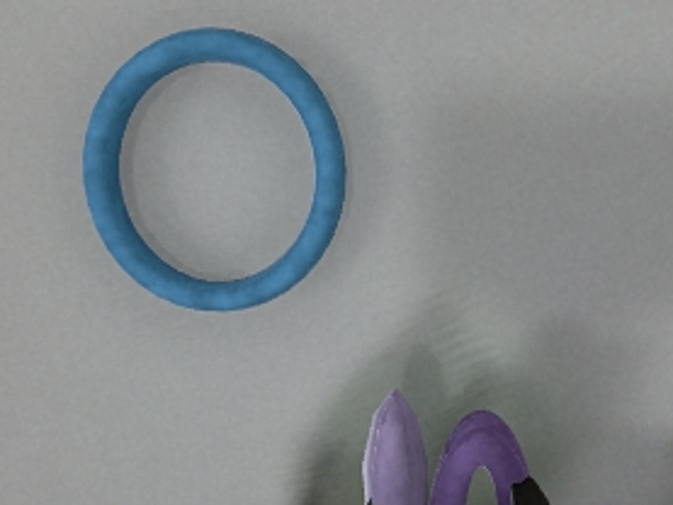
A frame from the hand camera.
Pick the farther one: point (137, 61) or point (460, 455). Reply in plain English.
Point (137, 61) is deeper.
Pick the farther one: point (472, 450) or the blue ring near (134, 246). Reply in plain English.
The blue ring near (134, 246) is deeper.
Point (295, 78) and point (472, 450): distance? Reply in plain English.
Best guess: 2.3in.
